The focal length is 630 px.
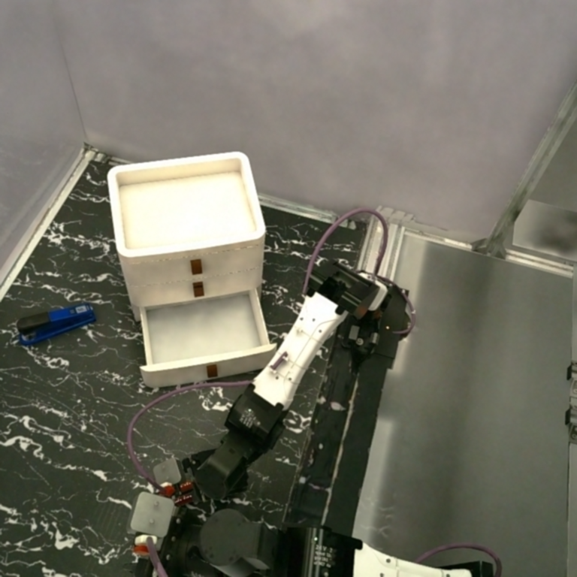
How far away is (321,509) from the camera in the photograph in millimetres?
1154

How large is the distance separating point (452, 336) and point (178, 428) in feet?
2.024

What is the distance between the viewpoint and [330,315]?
0.936 metres

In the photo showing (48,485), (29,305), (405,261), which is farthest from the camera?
(405,261)

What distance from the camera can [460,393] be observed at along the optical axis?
51.19 inches

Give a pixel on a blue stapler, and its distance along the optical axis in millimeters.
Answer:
(70, 316), 1282 millimeters

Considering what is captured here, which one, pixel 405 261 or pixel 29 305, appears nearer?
pixel 29 305

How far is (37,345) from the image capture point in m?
1.285

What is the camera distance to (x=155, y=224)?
117.5 centimetres

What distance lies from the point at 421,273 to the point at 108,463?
79.5 cm

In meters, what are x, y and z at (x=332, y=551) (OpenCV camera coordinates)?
(0.048, 0.290, 0.690)

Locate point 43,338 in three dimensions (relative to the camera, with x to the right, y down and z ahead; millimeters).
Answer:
(-502, 102, 1285)

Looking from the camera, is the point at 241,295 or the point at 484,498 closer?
the point at 484,498

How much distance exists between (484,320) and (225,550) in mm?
931

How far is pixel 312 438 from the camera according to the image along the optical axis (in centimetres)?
122.6

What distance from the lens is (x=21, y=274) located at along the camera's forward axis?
1.374 meters

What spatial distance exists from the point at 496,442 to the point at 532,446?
7.1 cm

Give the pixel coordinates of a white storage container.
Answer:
[165, 252]

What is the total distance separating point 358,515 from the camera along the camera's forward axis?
115.1cm
